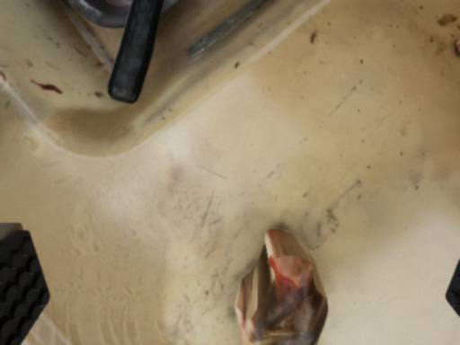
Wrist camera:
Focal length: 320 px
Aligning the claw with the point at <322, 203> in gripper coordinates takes 2.8 inches right and 3.4 inches down.
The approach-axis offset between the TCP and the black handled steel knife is 7.7 inches.
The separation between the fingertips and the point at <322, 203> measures 7.5 inches.
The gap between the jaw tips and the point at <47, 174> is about 8.9 inches.
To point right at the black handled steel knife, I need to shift 3.3 inches left and 1.2 inches up.
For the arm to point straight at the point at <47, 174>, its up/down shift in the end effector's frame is 2.4 inches down.
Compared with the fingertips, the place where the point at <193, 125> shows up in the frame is higher.
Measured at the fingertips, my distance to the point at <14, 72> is 10.1 inches.
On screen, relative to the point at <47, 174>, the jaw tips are lower.
